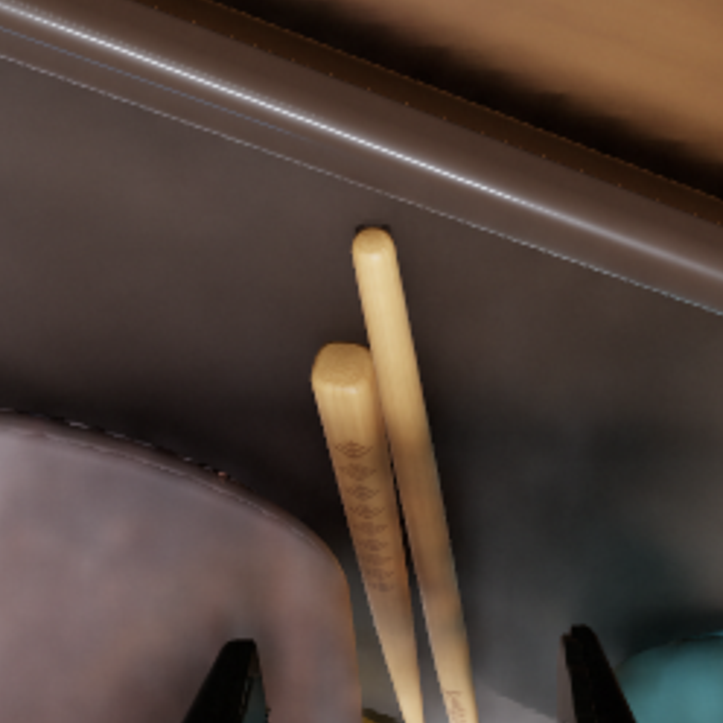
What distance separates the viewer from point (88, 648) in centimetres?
13.2

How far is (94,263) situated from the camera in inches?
4.71

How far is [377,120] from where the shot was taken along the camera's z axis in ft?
0.229

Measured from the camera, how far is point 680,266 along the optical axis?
0.075 meters

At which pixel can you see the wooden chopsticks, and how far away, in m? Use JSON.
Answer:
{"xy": [362, 441], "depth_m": 0.132}

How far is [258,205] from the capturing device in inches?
4.11

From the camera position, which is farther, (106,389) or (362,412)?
(106,389)

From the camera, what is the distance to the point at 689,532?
15.7 cm

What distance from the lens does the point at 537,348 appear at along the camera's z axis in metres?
0.118

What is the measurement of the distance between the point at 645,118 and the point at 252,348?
5.8 cm

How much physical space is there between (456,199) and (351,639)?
11.6 centimetres

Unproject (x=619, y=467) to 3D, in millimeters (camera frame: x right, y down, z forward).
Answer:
(34, 14, 142)

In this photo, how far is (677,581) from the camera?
0.177 m

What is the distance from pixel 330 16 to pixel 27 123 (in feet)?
0.101

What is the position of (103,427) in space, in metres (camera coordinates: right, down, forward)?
(-0.036, 0.009, 0.160)

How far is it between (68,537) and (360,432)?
39 millimetres
